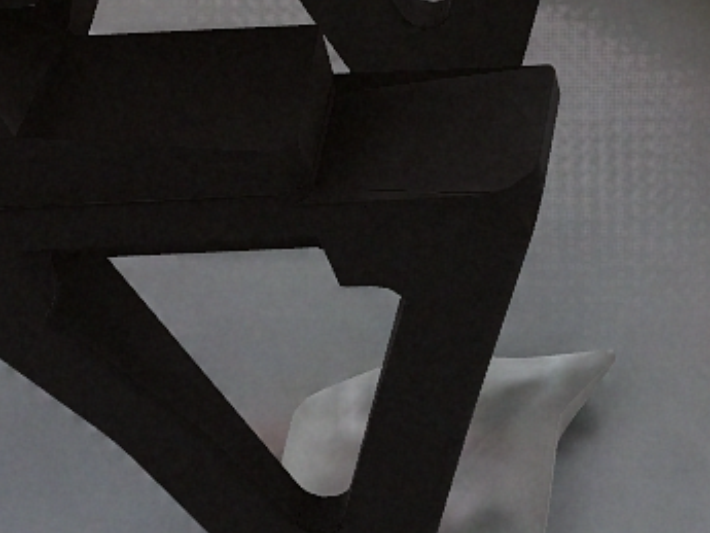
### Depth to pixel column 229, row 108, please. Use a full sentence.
The estimated depth of pixel column 229, row 108 from the camera is 48.1 cm.

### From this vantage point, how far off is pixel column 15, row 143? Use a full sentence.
The depth of pixel column 15, row 143 is 47.8 cm.

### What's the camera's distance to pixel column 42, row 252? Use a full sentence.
From the viewpoint of this photo, pixel column 42, row 252 is 49.1 cm away.

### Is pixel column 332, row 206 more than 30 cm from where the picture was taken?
yes

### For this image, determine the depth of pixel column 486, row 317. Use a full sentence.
From where the picture was taken, pixel column 486, row 317 is about 49.2 cm away.

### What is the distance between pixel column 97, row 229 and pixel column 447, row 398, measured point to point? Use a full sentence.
Pixel column 97, row 229 and pixel column 447, row 398 are 4.5 cm apart.

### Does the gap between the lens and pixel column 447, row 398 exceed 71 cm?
no

